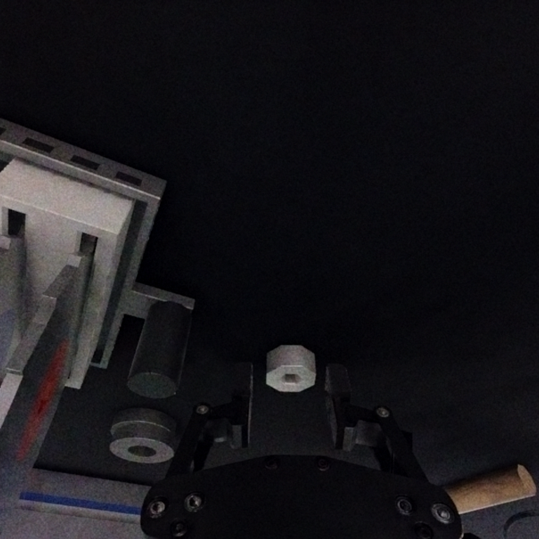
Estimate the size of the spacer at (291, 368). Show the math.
True size ≈ 2.2 cm
Edges: (266, 368), (315, 368)
Apparent size = 315 - 266 = 49 px
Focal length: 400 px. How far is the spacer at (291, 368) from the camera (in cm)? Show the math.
Depth = focal length * true size / apparent size = 400 * 2.2 / 49 = 18.0 cm
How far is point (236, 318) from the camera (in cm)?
16.7
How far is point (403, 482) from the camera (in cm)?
11.9
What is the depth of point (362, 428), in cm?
15.1
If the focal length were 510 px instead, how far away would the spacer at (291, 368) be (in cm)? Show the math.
Depth = focal length * true size / apparent size = 510 * 2.2 / 49 = 22.9 cm
